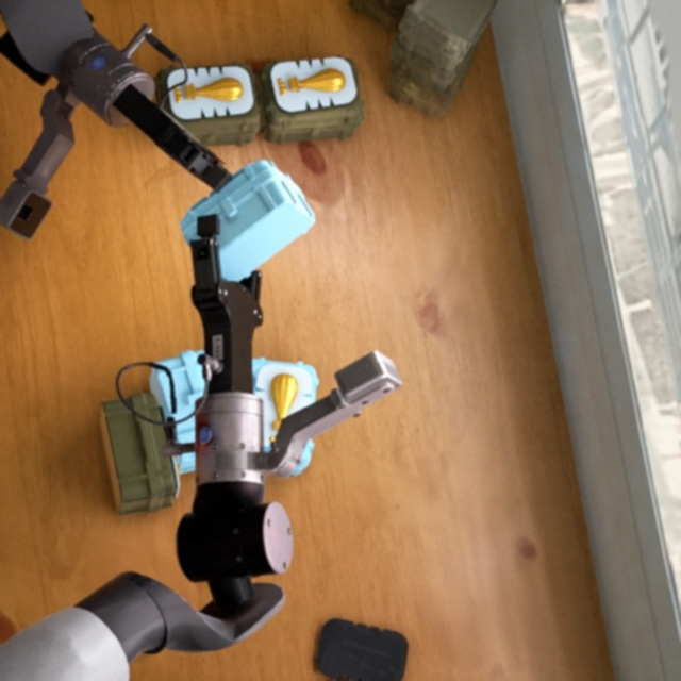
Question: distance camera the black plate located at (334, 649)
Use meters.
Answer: 1.78

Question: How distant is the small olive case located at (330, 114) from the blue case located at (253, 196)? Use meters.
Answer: 0.28

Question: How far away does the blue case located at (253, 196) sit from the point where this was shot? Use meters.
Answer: 1.66

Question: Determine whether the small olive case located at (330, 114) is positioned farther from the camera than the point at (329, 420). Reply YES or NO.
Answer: YES.

